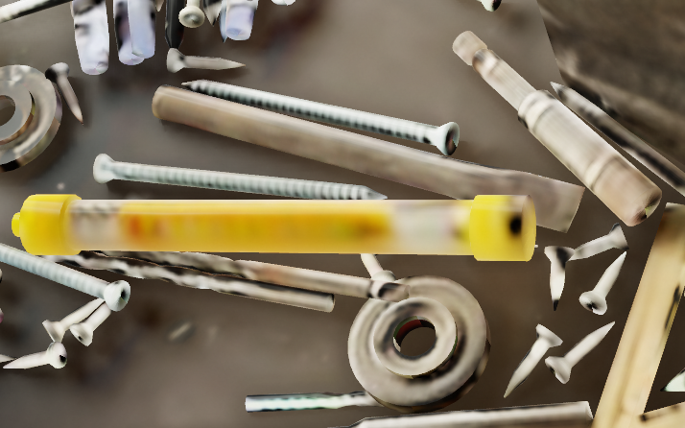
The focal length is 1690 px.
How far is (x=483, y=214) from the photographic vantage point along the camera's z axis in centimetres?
37.3

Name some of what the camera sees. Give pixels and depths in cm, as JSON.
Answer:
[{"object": "wooden strip", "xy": [647, 303], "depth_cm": 36.8}, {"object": "bit holder", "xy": [624, 192], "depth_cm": 37.6}, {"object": "long screw", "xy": [79, 280], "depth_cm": 41.2}, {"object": "thick metal ring", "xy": [24, 142], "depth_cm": 43.9}, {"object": "small screw", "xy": [596, 303], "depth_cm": 37.4}]

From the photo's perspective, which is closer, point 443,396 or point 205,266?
point 443,396

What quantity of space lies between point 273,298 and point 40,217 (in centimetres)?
6.1

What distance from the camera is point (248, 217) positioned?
0.393 metres

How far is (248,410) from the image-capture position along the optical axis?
38.9cm

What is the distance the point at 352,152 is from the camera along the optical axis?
407mm

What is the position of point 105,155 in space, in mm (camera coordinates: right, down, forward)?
(-60, -15, 427)

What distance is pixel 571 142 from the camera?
1.268 feet

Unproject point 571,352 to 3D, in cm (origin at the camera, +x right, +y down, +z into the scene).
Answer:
(5.0, 3.0, 37.0)

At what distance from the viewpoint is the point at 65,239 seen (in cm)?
41.0

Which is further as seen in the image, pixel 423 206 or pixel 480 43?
pixel 480 43

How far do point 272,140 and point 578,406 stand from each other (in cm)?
10.6

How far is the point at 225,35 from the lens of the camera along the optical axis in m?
0.439

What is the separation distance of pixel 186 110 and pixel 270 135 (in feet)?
0.081

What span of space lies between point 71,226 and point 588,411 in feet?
0.436

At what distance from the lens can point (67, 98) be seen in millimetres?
442

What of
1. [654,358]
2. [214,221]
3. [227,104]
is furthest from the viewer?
[227,104]
